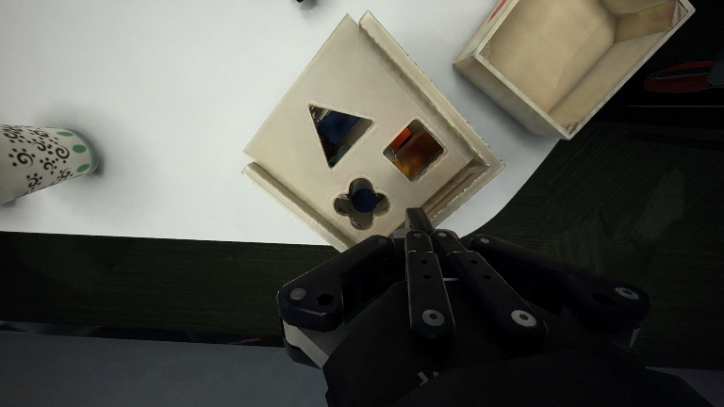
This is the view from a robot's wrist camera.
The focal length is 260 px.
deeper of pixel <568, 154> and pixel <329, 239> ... Pixel <568, 154>
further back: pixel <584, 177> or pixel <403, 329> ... Pixel <584, 177>
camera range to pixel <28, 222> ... 37.2 cm
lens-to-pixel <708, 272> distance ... 123.6 cm
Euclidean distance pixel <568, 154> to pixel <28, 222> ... 151.0 cm
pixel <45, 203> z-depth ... 36.0 cm
